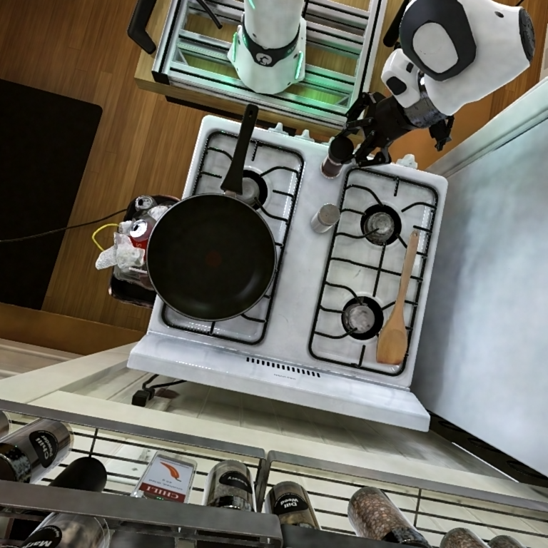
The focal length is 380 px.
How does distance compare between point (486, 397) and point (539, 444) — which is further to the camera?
point (486, 397)

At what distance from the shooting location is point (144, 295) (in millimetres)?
1287

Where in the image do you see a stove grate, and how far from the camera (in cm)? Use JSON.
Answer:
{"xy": [257, 143], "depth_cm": 85.4}

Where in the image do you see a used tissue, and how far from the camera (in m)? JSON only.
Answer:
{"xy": [115, 255], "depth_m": 1.028}

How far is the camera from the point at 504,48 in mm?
488

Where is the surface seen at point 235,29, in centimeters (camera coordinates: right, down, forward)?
(-9.8, -61.6, 95.6)

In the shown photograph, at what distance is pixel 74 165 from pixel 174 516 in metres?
1.86

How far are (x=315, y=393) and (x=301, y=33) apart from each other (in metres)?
0.83

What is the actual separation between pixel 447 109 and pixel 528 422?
51.7 cm

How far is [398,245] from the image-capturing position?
3.019 ft

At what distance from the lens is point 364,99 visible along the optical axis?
0.70 metres

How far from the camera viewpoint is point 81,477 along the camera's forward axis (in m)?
0.30

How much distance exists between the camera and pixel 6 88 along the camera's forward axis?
1.75m

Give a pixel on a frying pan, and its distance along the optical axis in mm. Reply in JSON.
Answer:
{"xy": [206, 277], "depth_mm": 814}

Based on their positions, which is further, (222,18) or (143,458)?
(222,18)

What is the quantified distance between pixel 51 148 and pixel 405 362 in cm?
176.9

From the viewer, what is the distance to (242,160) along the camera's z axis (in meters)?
0.78

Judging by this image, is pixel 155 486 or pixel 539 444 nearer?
pixel 155 486

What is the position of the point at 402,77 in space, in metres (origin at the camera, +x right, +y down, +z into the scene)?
(0.197, -0.300, 0.579)

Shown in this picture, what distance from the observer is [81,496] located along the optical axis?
0.729 feet

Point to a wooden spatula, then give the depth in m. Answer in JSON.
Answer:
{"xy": [389, 336], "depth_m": 0.841}
